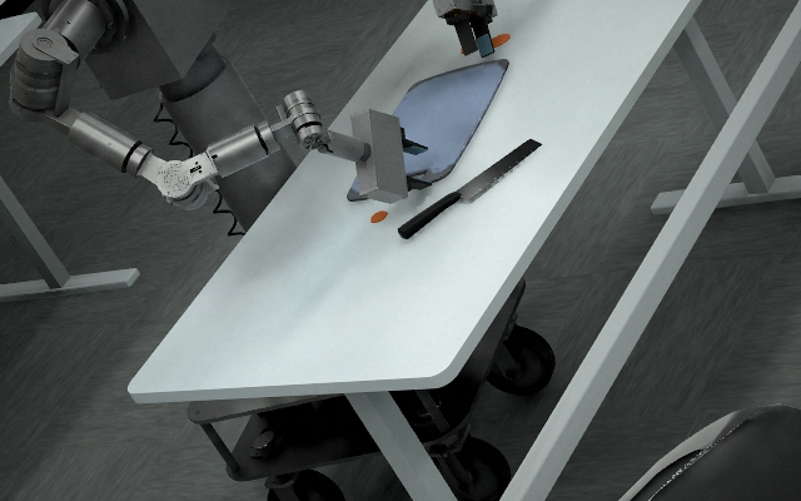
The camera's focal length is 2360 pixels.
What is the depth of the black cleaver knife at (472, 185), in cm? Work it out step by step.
True size ≈ 30.2 cm
Endpoints: (400, 235), (538, 142)
Size in pixels = sqrt((538 - 400)^2 + (235 - 142)^2) = 166 px
Distance from the camera = focal length * true size / size in pixels = 2360 * 30.2 / 166 = 429.3 cm
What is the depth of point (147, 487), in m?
5.549
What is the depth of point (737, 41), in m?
5.891
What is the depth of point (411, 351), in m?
3.844
